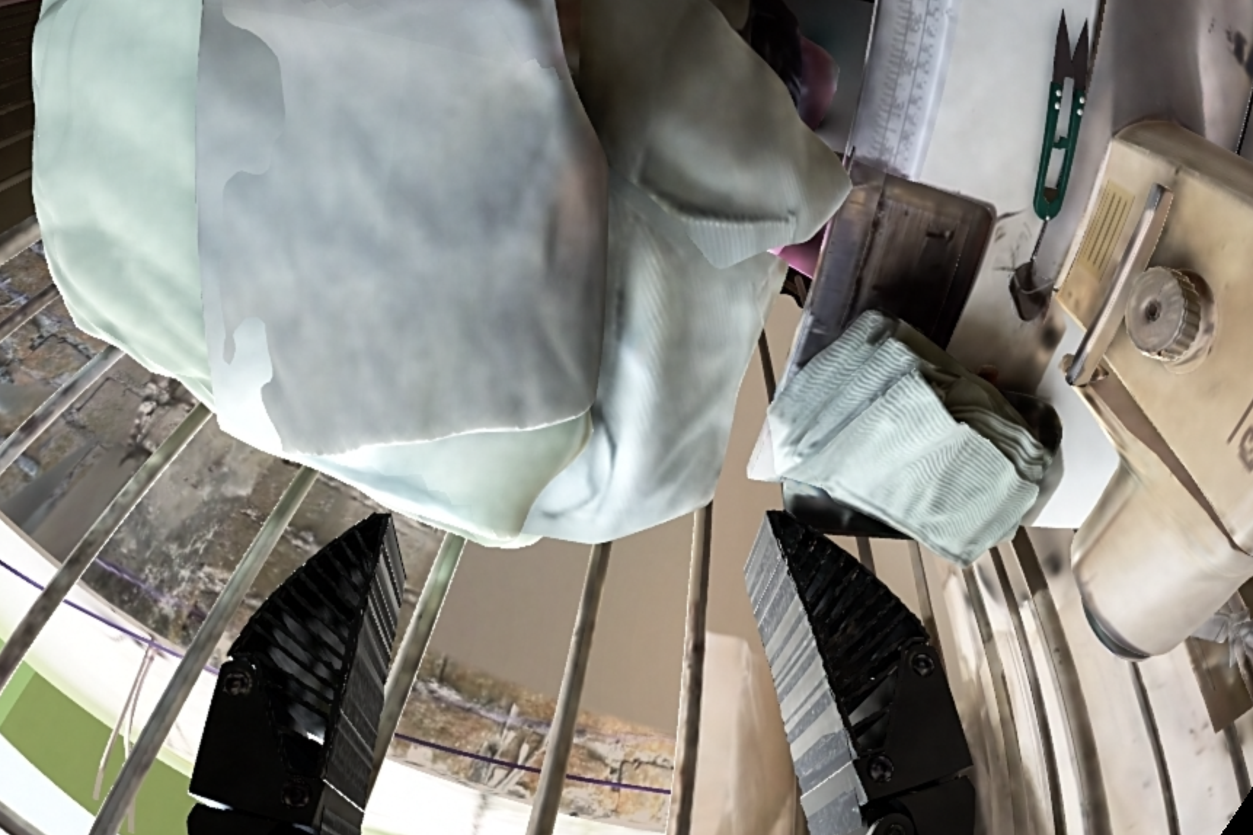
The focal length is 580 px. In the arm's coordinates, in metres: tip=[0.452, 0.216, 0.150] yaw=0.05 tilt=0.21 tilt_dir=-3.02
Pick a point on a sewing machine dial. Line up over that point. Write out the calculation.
Sewing machine dial: at (1160, 317)
Where the gripper would land: (619, 314)
Offset right in the picture ≈ 0.273 m
Offset up in the picture ≈ 0.033 m
Picture right, in the arm's axes = (cos(yaw), sin(yaw)) = (cos(0.05), sin(0.05)) = (0.999, 0.050)
Picture up, in the arm's axes = (-sin(yaw), cos(yaw)) = (-0.050, 0.999)
Move = offset right * picture right + offset up * picture up = 0.273 * (0.999, 0.050) + 0.033 * (-0.050, 0.999) = (0.271, 0.047) m
Target = tip + move = (0.452, 0.216) + (0.271, 0.047) = (0.723, 0.263) m
Length of the move = sqrt(0.271^2 + 0.047^2) = 0.275 m
Lined up already (within 0.02 m)? 0.275 >= 0.02, so no
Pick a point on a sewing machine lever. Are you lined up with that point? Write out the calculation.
Sewing machine lever: at (1122, 278)
Where the gripper would land: (619, 314)
Offset right in the picture ≈ 0.271 m
Offset up in the picture ≈ 0.035 m
Picture right, in the arm's axes = (cos(yaw), sin(yaw)) = (cos(0.05), sin(0.05)) = (0.999, 0.050)
Picture up, in the arm's axes = (-sin(yaw), cos(yaw)) = (-0.050, 0.999)
Move = offset right * picture right + offset up * picture up = 0.271 * (0.999, 0.050) + 0.035 * (-0.050, 0.999) = (0.269, 0.049) m
Target = tip + move = (0.452, 0.216) + (0.269, 0.049) = (0.721, 0.265) m
Length of the move = sqrt(0.269^2 + 0.049^2) = 0.273 m
Lined up (within 0.02 m)? 0.273 >= 0.02, so no
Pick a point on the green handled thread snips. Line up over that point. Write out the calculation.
Green handled thread snips: at (1051, 200)
Where the gripper would land: (619, 314)
Offset right in the picture ≈ 0.260 m
Offset up in the picture ≈ 0.051 m
Picture right, in the arm's axes = (cos(yaw), sin(yaw)) = (cos(0.05), sin(0.05)) = (0.999, 0.050)
Picture up, in the arm's axes = (-sin(yaw), cos(yaw)) = (-0.050, 0.999)
Move = offset right * picture right + offset up * picture up = 0.260 * (0.999, 0.050) + 0.051 * (-0.050, 0.999) = (0.257, 0.064) m
Target = tip + move = (0.452, 0.216) + (0.257, 0.064) = (0.709, 0.280) m
Length of the move = sqrt(0.257^2 + 0.064^2) = 0.265 m
Lined up already (within 0.02 m)? 0.265 >= 0.02, so no
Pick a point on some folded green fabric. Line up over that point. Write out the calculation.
Folded green fabric: at (927, 472)
Where the gripper would land: (619, 314)
Offset right in the picture ≈ 0.199 m
Offset up in the picture ≈ -0.113 m
Picture right, in the arm's axes = (cos(yaw), sin(yaw)) = (cos(0.05), sin(0.05)) = (0.999, 0.050)
Picture up, in the arm's axes = (-sin(yaw), cos(yaw)) = (-0.050, 0.999)
Move = offset right * picture right + offset up * picture up = 0.199 * (0.999, 0.050) + (-0.113) * (-0.050, 0.999) = (0.204, -0.103) m
Target = tip + move = (0.452, 0.216) + (0.204, -0.103) = (0.656, 0.113) m
Length of the move = sqrt(0.204^2 + (-0.103)^2) = 0.229 m
Lined up already (within 0.02 m)? 0.229 >= 0.02, so no
